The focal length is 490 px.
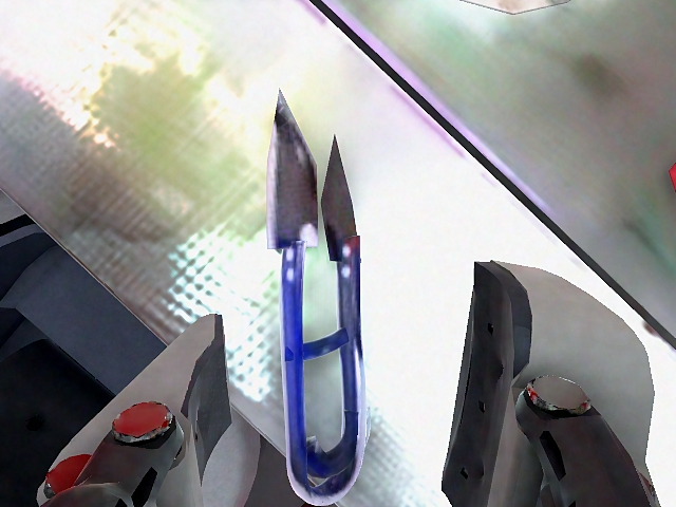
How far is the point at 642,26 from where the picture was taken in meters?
0.170

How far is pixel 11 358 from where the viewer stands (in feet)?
2.069

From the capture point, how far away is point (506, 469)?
71 millimetres

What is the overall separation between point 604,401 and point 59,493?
0.233 feet

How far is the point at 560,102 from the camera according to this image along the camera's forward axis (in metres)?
0.168

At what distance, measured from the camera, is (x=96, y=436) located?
0.253 feet

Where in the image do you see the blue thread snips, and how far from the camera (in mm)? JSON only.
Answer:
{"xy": [287, 147], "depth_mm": 157}

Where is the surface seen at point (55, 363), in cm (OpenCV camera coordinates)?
(-38.4, 15.0, 66.2)

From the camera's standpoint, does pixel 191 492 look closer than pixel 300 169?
Yes

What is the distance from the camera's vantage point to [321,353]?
0.505ft

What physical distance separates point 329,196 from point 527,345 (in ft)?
0.314

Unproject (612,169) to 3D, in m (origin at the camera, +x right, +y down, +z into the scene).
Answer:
(0.094, -0.029, 0.168)

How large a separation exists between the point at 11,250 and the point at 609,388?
66.1 cm

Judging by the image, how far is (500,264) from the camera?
89mm

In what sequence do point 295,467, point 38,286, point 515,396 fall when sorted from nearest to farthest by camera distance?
point 515,396
point 295,467
point 38,286

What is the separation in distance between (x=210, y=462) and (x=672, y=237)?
516 millimetres

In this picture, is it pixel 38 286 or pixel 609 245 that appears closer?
pixel 609 245

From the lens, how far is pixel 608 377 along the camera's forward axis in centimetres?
7.1
